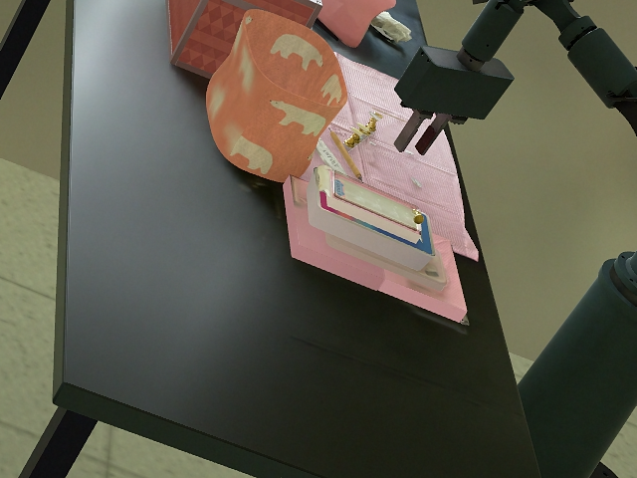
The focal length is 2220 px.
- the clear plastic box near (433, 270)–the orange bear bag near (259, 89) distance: 0.31 meters.
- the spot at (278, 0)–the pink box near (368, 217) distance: 0.37 meters.
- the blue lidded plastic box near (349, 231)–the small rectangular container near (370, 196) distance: 0.06 meters.
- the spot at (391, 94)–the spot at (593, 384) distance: 0.52 meters.
